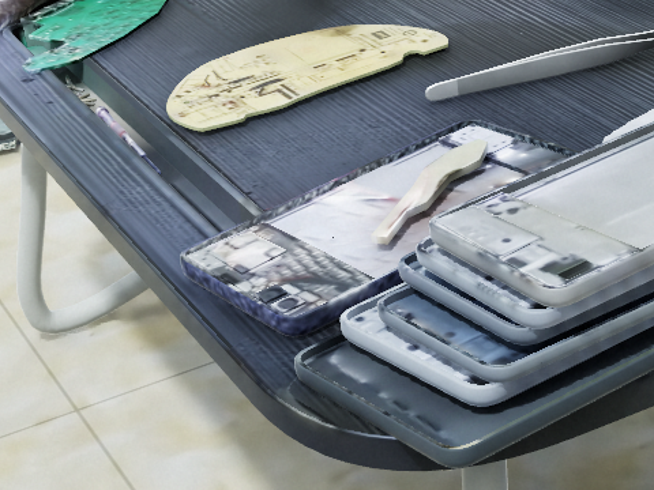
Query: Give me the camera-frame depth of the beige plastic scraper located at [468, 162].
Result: Estimated at 25.8 inches.
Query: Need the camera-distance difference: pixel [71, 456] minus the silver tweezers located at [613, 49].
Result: Pixel [71, 456] is 10.0 inches farther back.
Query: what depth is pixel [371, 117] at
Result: Depth: 28.8 inches.
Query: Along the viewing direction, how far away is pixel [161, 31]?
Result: I'd estimate 33.5 inches.
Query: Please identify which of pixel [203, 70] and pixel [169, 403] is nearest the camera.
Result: Closer: pixel [203, 70]
